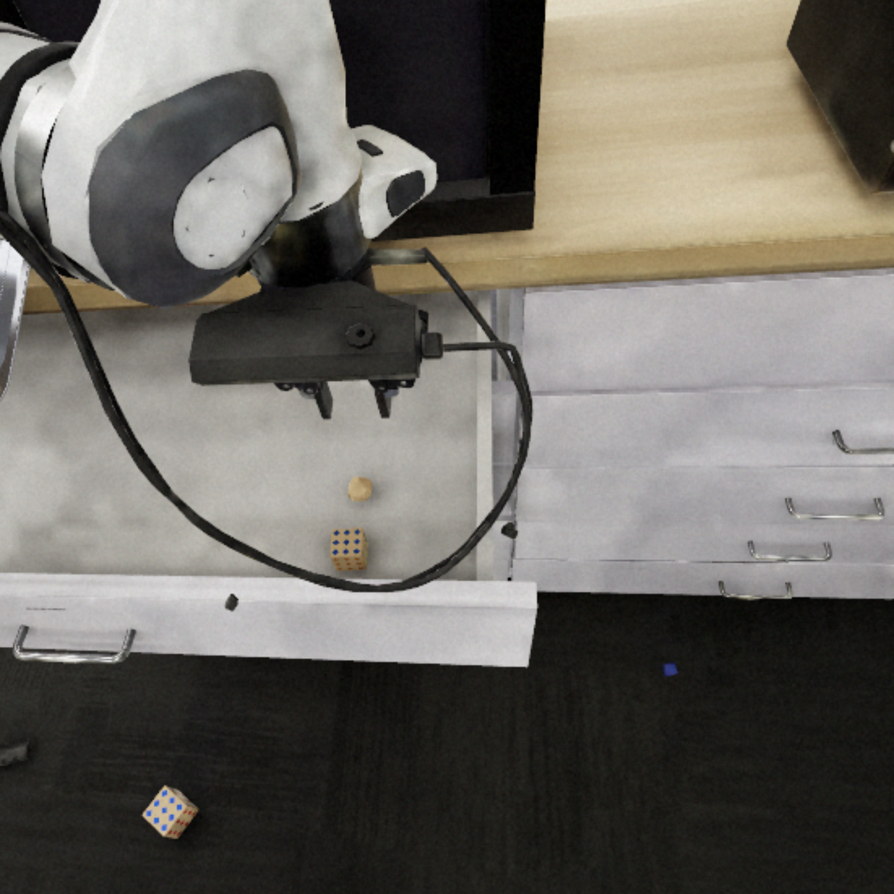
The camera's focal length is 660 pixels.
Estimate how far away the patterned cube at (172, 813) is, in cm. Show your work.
Physical span ≈ 7.3 cm
Edges: (154, 800), (187, 825)
Span in the image = sqrt((187 - 154)^2 + (825 - 800)^2) = 41 px
Depth = focal length * physical span / span in the image = 660 * 7.3 / 41 = 117.5 cm
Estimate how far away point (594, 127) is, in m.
0.648
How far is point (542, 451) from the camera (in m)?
0.794
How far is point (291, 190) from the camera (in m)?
0.305
